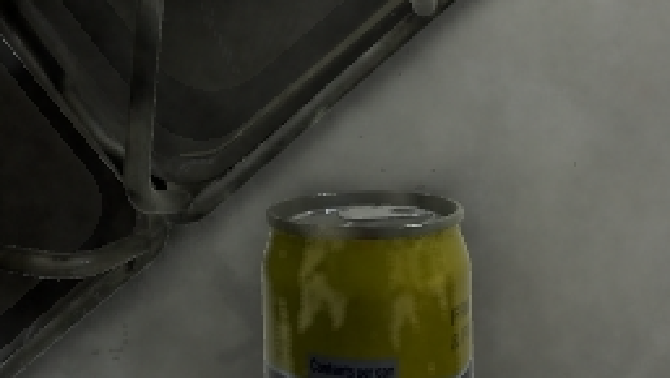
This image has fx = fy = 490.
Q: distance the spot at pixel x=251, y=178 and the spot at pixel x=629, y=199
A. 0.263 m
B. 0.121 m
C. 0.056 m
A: B.
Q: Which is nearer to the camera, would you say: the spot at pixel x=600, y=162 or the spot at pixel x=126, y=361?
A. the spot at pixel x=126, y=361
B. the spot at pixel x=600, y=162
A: B.
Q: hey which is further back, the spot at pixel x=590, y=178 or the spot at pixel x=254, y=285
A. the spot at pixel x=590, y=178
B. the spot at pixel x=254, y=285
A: B.
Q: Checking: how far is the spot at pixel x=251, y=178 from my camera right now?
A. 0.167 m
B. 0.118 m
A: A.
